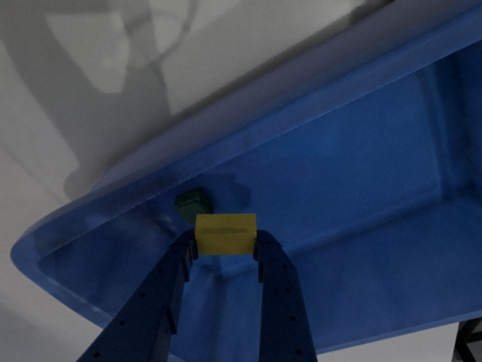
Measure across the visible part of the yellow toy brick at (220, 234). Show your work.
Physical size ≈ 2.4 cm
Edge pixels: (194, 234), (256, 234)
Apparent size = 256 − 194 = 62 px
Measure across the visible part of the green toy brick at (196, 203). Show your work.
Physical size ≈ 1.9 cm
Edge pixels: (179, 213), (208, 197)
Apparent size = √((208 − 179)² + (213 − 197)²) = 33 px
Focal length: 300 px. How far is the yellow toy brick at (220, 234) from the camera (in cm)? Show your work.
Distance = focal length × physical size ÷ apparent size = 300 × 2.4 ÷ 62 = 11.6 cm
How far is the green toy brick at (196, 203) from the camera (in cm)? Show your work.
Distance = focal length × physical size ÷ apparent size = 300 × 1.9 ÷ 33 = 17.3 cm
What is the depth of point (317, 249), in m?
0.194
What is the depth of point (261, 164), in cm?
15.9
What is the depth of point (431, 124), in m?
0.144
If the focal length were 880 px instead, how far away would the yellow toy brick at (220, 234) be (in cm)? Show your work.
Distance = focal length × physical size ÷ apparent size = 880 × 2.4 ÷ 62 = 34.1 cm
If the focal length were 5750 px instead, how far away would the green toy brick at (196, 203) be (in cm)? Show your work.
Distance = focal length × physical size ÷ apparent size = 5750 × 1.9 ÷ 33 = 331.1 cm
